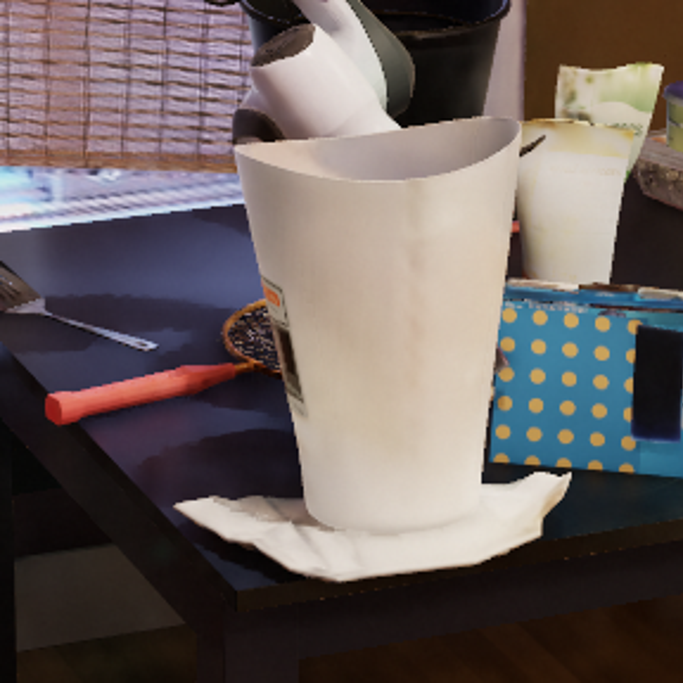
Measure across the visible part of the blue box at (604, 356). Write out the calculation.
Physical span ≈ 16.9 cm
Edges: (596, 469), (610, 285)
Apparent span = √((610 − 596)² + (469 − 285)²) = 185 px
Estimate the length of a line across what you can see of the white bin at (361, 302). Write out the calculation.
Physical span ≈ 36.1 cm
Edges: (377, 133), (423, 530)
Apparent span = √((423 − 377)² + (530 − 133)²) = 400 px
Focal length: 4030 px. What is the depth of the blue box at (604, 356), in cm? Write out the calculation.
Depth = focal length × physical span ÷ apparent span = 4030 × 16.9 ÷ 185 = 368.1 cm
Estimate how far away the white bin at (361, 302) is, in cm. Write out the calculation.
Depth = focal length × physical span ÷ apparent span = 4030 × 36.1 ÷ 400 = 363.7 cm
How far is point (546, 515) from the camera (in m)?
3.57
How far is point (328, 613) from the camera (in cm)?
352.7
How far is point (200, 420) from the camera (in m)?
3.75
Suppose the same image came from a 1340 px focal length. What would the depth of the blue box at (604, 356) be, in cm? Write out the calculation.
Depth = focal length × physical span ÷ apparent span = 1340 × 16.9 ÷ 185 = 122.4 cm
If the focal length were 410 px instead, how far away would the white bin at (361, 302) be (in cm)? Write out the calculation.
Depth = focal length × physical span ÷ apparent span = 410 × 36.1 ÷ 400 = 37.0 cm
